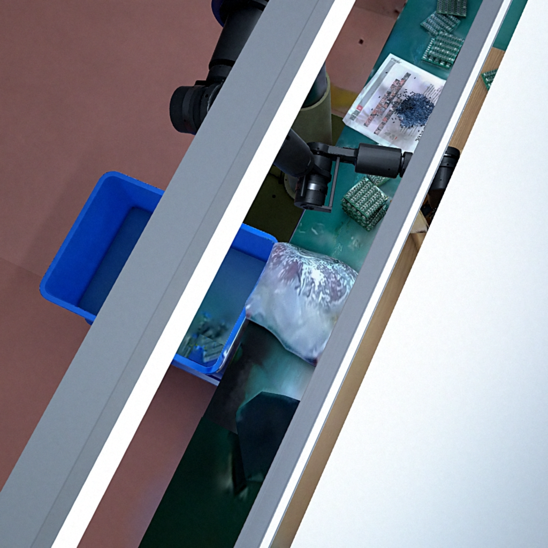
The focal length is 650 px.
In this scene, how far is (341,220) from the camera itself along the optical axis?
70.94 inches

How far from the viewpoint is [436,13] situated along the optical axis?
1955mm

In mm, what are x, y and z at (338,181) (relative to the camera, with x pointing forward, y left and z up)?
(1836, -183, 264)

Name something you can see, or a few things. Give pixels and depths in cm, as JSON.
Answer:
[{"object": "newspaper", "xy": [391, 83], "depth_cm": 190.6}, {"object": "green circuit board", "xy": [444, 48], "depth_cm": 190.5}]

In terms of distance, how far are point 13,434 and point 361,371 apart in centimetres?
154.8

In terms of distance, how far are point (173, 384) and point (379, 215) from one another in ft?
3.77

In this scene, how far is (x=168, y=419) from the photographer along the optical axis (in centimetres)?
246.2

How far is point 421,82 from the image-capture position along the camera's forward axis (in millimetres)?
1896

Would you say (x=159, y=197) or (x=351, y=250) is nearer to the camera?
(x=351, y=250)

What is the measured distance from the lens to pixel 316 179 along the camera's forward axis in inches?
54.15

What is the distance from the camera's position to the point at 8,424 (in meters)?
2.52

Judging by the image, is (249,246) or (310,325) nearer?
(310,325)

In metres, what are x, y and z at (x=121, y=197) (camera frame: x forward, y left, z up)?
(2.093, 0.493, 0.247)

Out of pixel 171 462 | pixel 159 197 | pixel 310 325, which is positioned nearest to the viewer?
pixel 310 325

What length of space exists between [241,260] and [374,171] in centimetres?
78.5

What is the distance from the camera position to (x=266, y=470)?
64.16 inches

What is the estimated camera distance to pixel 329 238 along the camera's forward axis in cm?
179.0

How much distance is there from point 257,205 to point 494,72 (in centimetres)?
88.6
